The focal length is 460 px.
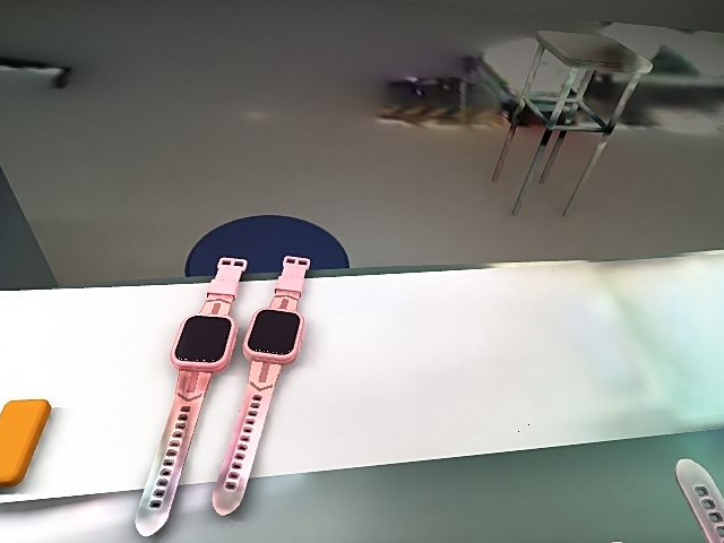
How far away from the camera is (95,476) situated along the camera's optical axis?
0.291m

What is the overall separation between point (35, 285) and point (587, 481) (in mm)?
1007

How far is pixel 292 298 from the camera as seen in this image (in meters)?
0.412

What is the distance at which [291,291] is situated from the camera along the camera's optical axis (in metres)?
0.414

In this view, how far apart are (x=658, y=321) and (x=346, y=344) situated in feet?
1.024

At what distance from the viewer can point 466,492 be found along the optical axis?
312 mm

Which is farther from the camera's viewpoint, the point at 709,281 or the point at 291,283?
the point at 709,281

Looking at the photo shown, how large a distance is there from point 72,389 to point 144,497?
0.344 feet

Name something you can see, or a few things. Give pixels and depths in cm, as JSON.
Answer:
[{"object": "orange block", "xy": [8, 436], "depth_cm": 29.1}, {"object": "pink watch", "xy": [683, 470], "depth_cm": 25.2}]

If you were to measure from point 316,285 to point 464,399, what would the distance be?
6.68 inches

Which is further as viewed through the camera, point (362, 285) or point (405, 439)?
point (362, 285)

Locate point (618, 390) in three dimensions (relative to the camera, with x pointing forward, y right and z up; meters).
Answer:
(0.382, 0.215, -0.100)

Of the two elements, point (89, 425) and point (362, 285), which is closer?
point (89, 425)

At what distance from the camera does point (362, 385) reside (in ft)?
1.179

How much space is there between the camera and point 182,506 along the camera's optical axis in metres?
0.287

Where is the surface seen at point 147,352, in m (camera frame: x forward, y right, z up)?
(0.360, -0.169, -0.064)

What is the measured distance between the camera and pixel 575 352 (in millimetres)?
408

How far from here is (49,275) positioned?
3.161 ft
